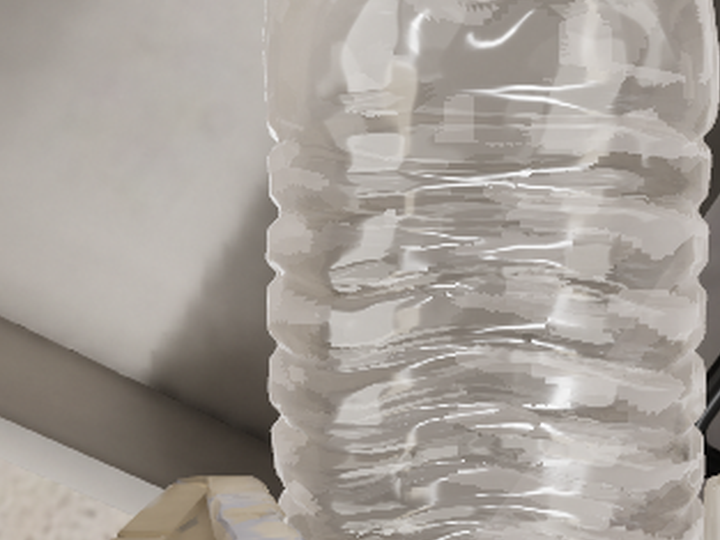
For this image, determine the depth of the spot at <40, 309>. Answer in cm. Use a full sentence. Along the camera's viewing axis, the spot at <40, 309> is 63.1 centimetres out.
Quick one: the water bottle at <424, 244> or the spot at <171, 357>, which is farther out from the camera? Use a full sentence. Of the spot at <171, 357> and the water bottle at <424, 244>, the one sitting further away is the spot at <171, 357>.
What's the camera depth reading for the spot at <86, 132> (cm)? Use a full sentence. The spot at <86, 132> has a depth from the camera of 60.3 centimetres.
Depth of the spot at <88, 504> from the viewer (cm)? Use a full sentence. The range from the camera to the spot at <88, 504> is 104.2 centimetres.
